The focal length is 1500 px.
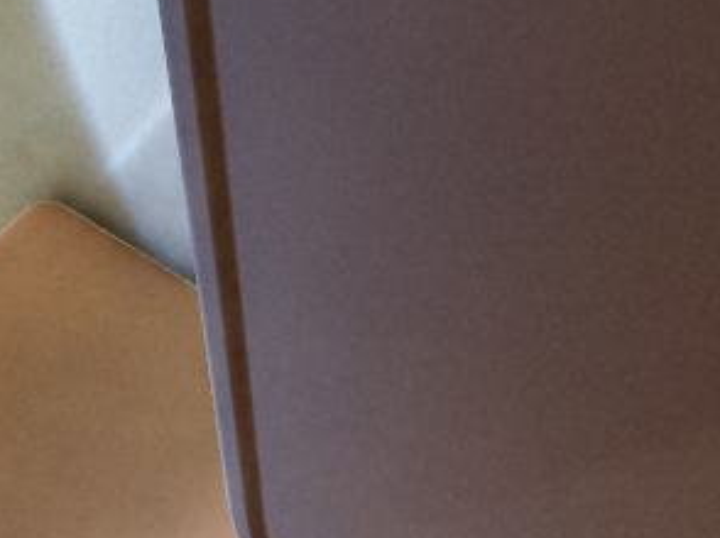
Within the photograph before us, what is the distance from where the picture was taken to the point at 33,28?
1.655 feet

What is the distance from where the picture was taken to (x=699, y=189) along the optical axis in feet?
0.678

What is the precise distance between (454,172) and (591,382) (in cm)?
4.5

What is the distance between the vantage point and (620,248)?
0.728 ft

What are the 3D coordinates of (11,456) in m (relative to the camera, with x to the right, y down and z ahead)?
(-0.119, 0.064, 0.501)

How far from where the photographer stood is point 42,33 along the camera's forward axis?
1.653 ft

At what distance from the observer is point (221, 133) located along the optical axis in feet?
0.818

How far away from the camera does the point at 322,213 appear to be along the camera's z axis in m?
0.251

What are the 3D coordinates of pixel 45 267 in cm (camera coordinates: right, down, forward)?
(-11.7, -0.1, 54.9)

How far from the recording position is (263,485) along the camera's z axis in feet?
1.088

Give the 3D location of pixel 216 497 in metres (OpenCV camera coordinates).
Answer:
(-0.049, 0.079, 0.512)

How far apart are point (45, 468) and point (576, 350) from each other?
0.983 ft

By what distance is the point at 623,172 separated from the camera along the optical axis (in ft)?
0.693

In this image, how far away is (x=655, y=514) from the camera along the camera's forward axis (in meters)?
0.265
